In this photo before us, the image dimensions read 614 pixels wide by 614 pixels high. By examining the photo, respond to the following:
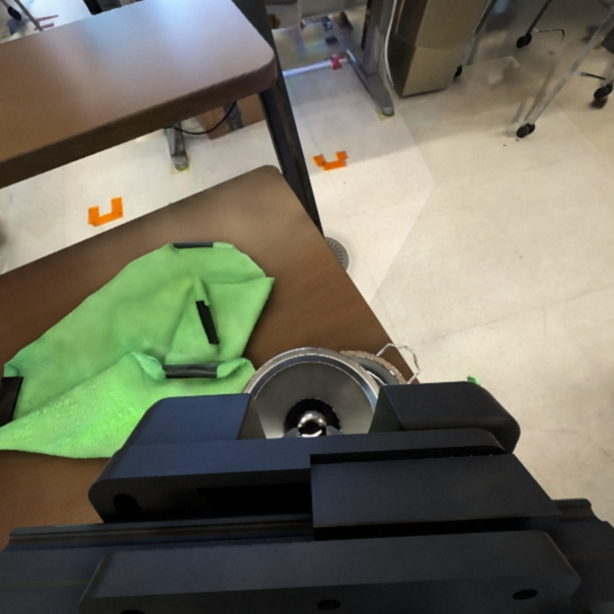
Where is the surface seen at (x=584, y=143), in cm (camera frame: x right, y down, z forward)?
(133.8, -78.8, 130.7)

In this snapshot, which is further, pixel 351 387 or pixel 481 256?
pixel 481 256

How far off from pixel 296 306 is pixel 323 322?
3.3cm

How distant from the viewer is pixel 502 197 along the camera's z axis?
120.2 centimetres

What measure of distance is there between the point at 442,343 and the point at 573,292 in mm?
578

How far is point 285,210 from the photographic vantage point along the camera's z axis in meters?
0.317

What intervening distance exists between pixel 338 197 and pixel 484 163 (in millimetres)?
720

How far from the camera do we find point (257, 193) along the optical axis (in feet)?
1.072

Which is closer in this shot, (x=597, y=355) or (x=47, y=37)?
(x=47, y=37)

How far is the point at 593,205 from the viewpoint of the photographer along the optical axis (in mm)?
1183

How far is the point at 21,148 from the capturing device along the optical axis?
0.175 m

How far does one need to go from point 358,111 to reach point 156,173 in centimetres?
107.2

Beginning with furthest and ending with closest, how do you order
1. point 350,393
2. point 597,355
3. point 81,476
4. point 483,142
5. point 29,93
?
point 483,142
point 597,355
point 81,476
point 29,93
point 350,393

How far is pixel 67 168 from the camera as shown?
1.283 meters

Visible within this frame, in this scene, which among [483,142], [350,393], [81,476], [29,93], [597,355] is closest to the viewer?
[350,393]

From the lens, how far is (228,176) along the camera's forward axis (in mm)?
1256

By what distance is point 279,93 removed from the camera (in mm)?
243

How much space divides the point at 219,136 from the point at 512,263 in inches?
58.38

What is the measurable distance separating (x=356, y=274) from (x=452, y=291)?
0.381 metres

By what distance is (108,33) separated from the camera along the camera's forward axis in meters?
0.223

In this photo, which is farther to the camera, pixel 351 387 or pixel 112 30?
pixel 112 30

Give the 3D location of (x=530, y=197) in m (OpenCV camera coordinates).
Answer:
(0.998, -0.489, 1.201)

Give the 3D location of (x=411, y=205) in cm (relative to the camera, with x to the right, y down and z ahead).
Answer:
(46.9, -45.3, 119.1)
